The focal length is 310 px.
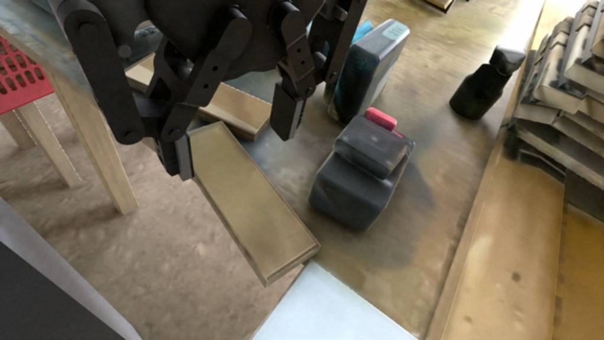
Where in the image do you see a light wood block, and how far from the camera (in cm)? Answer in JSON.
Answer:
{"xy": [268, 254], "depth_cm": 20.9}

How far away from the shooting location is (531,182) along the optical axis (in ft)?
0.98

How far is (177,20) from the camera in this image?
11.1 cm

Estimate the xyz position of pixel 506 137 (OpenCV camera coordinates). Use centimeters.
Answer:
(23.3, -3.7, 34.9)

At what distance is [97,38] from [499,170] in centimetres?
34.3

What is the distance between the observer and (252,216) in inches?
8.85

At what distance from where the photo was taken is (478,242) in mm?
250

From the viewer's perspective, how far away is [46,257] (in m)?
0.34

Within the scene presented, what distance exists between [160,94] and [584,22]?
0.47 metres

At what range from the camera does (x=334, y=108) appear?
317 mm

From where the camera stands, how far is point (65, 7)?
3.59 inches

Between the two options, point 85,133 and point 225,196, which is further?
point 85,133

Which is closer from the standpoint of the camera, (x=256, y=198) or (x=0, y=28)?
(x=256, y=198)

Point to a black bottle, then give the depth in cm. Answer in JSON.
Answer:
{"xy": [468, 93], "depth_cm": 35.7}

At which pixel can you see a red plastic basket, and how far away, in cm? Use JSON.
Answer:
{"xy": [7, 101], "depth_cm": 69.2}

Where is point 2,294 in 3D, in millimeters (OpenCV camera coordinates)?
(-241, 101, 247)

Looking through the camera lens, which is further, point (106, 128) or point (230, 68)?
point (106, 128)

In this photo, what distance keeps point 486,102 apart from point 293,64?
0.30 metres

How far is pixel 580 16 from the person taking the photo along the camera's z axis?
1.356 feet

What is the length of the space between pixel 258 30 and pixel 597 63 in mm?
306
